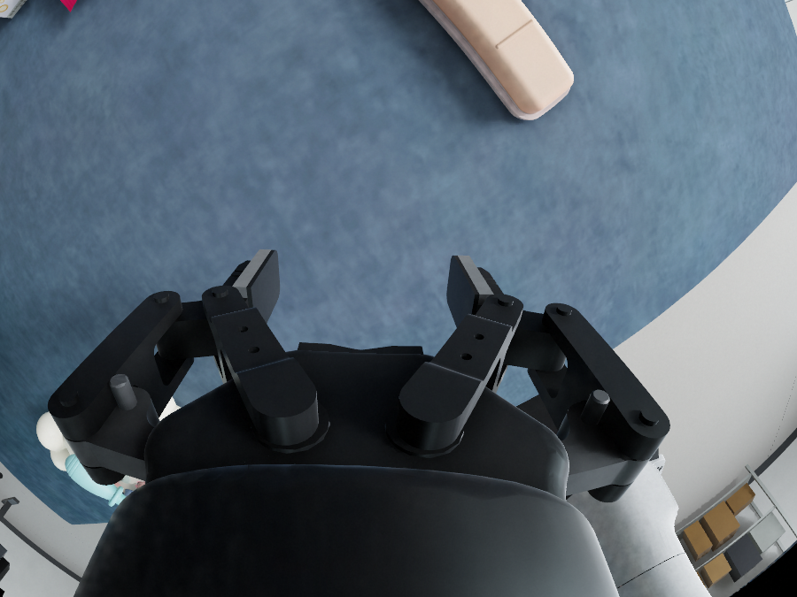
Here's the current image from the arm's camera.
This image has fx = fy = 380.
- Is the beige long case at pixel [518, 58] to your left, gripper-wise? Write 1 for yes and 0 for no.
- 0
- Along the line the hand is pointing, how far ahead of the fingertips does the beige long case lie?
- 69 millimetres from the fingertips.
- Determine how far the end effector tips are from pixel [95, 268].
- Close to 244 millimetres.
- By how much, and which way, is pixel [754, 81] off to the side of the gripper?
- Best guess: 368 millimetres right.
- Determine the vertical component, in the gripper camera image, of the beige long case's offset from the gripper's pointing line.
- Around 101 millimetres up, I think.
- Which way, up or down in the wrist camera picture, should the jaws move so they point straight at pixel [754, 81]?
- Camera frame says up.
